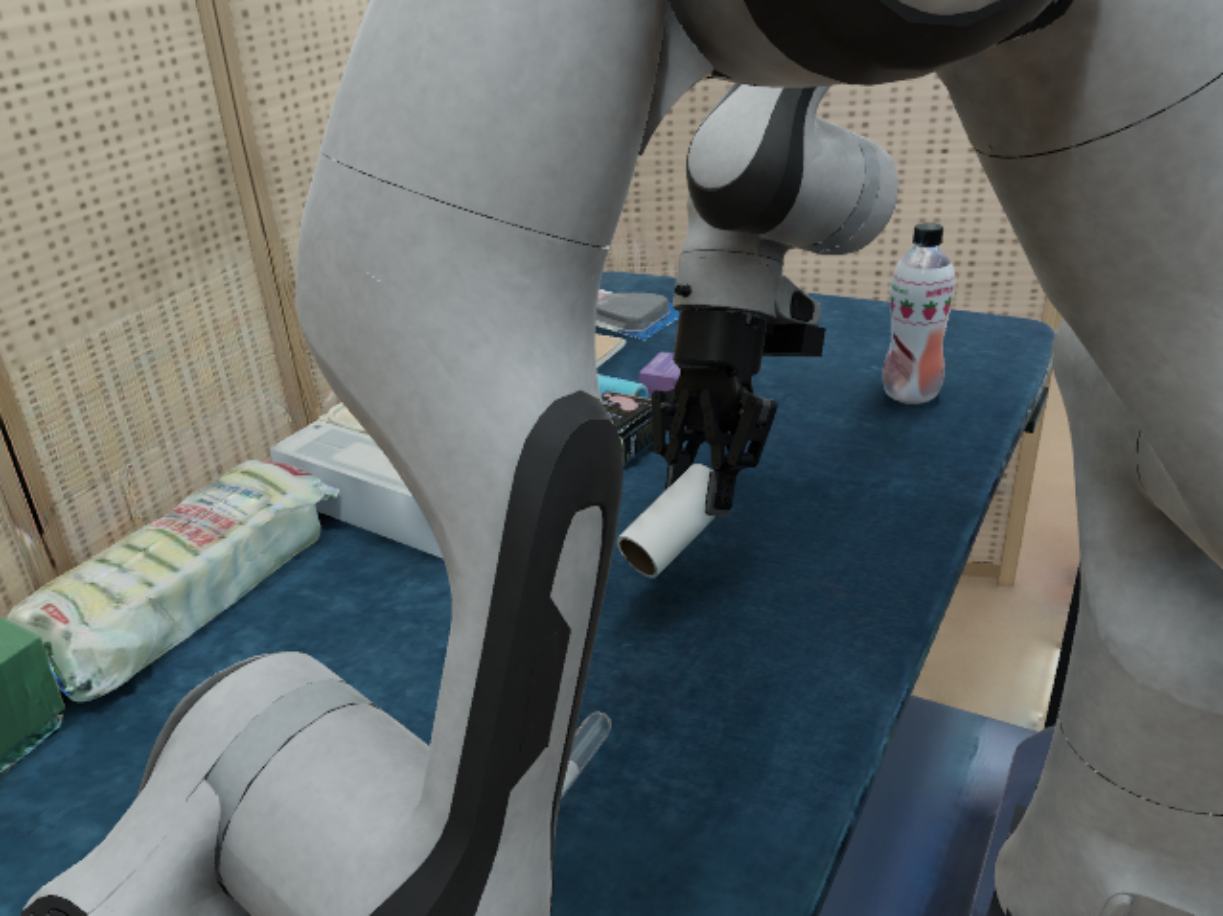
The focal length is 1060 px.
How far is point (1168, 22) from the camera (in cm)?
35.5
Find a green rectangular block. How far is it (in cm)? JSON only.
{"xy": [6, 698], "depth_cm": 86.6}
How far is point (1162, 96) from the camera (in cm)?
36.6
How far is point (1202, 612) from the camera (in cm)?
51.8
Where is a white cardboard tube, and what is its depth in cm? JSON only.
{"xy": [689, 520], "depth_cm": 88.8}
